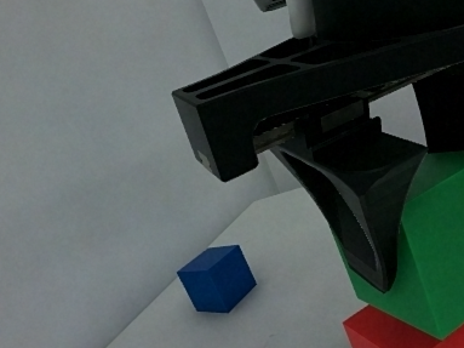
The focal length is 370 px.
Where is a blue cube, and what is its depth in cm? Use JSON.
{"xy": [228, 266], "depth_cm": 37.3}
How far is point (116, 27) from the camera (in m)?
0.538
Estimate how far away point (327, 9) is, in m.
0.095
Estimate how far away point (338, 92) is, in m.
0.083
